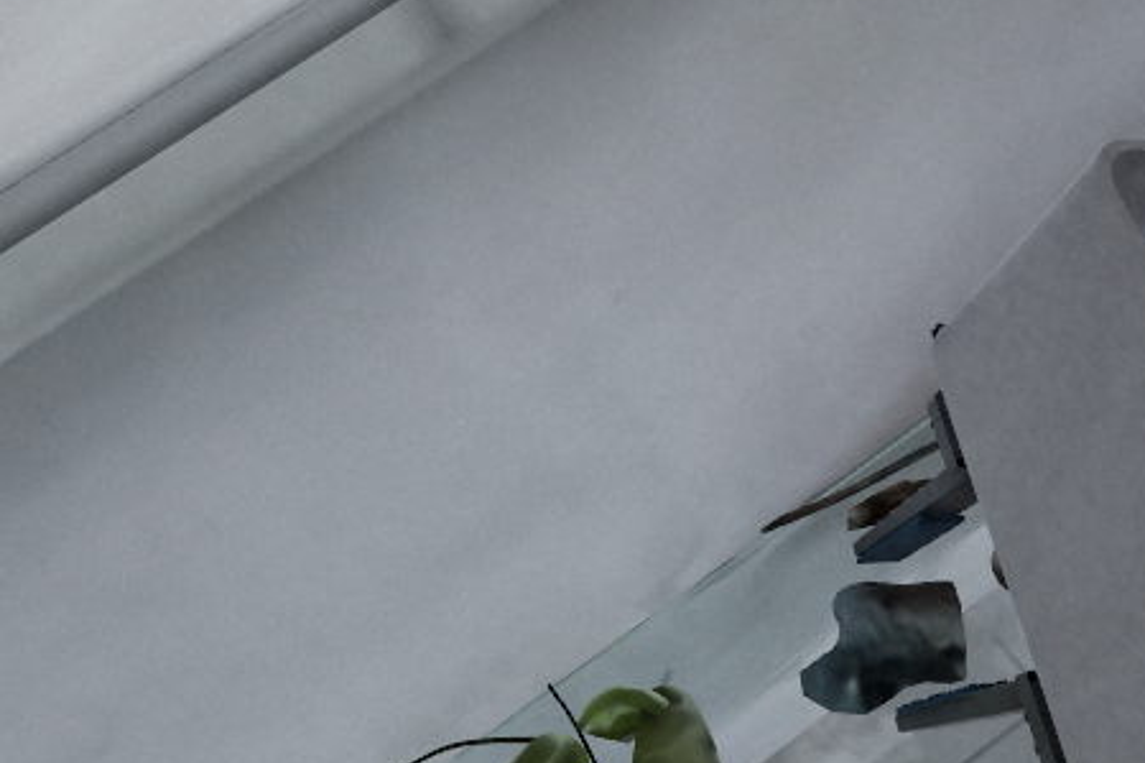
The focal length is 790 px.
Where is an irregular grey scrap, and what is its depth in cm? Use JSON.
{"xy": [883, 621], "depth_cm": 32.8}
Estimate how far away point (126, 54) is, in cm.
11.4
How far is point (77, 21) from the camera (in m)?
0.123
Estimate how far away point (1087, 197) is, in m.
0.197
